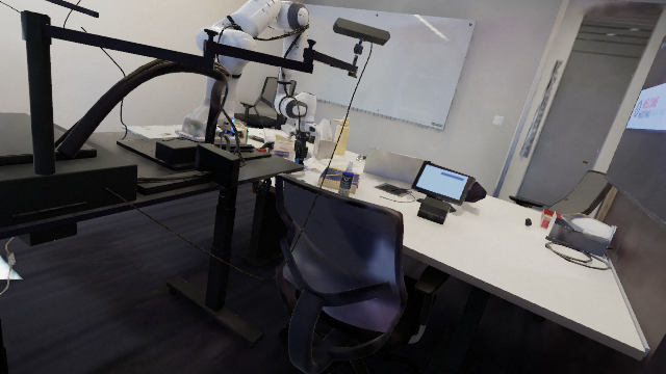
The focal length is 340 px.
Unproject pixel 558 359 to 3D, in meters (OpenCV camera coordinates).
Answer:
(1.088, 0.837, 1.663)

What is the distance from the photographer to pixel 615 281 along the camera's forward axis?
1.290m

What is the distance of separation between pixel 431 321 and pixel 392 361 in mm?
596

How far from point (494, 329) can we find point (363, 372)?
3.647ft

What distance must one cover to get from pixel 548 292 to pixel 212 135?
1172 mm

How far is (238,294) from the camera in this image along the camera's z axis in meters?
1.942

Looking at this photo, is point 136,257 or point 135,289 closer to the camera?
point 135,289

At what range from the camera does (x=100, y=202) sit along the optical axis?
2.428 feet

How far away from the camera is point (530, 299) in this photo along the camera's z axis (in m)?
1.028

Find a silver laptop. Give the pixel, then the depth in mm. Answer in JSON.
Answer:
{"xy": [402, 164], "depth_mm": 1924}

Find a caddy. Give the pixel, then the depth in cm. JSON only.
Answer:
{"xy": [564, 230], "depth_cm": 156.0}

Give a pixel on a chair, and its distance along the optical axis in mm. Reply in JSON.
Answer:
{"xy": [329, 257], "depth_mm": 1152}

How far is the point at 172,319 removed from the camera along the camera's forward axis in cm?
166.9

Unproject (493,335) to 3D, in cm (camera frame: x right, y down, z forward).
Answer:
(96.2, 88.7, 206.1)

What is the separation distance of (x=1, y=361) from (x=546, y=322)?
2.735m

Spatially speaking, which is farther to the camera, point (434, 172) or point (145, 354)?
point (434, 172)

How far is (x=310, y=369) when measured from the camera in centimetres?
110.9

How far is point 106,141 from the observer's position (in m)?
1.169

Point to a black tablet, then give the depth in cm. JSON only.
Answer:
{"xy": [433, 174], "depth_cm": 175.3}

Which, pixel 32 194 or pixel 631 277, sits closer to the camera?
pixel 32 194

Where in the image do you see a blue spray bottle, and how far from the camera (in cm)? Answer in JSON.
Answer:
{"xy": [344, 187], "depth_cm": 145.0}

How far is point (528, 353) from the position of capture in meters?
1.962
